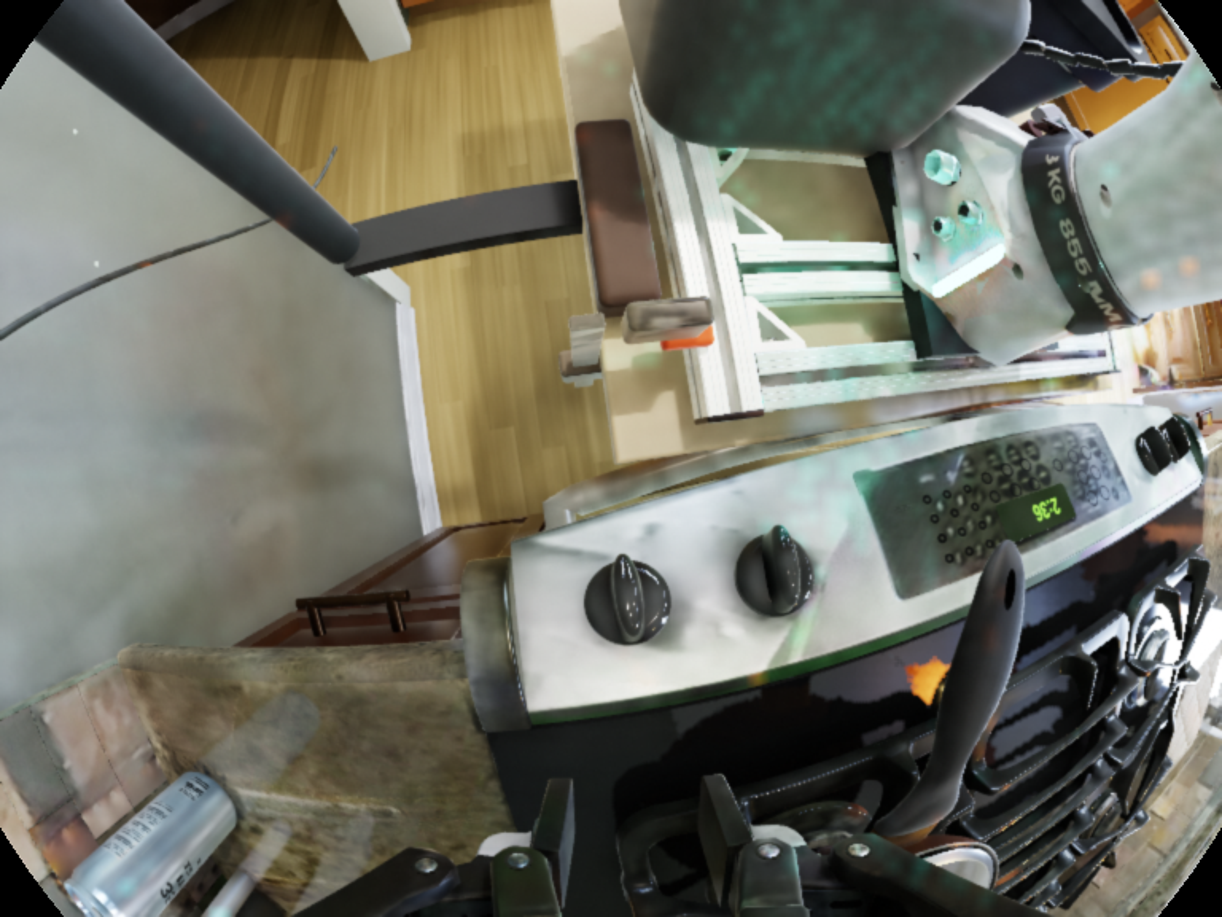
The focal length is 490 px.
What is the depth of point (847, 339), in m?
0.34
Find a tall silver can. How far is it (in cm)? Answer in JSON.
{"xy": [204, 809], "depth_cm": 19.0}
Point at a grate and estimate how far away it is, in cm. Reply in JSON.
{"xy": [1114, 624], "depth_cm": 22.8}
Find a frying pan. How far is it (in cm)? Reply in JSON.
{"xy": [993, 621], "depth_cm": 13.3}
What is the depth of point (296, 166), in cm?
107.5
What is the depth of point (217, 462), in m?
0.40
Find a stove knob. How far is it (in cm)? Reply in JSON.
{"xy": [637, 588], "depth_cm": 23.0}
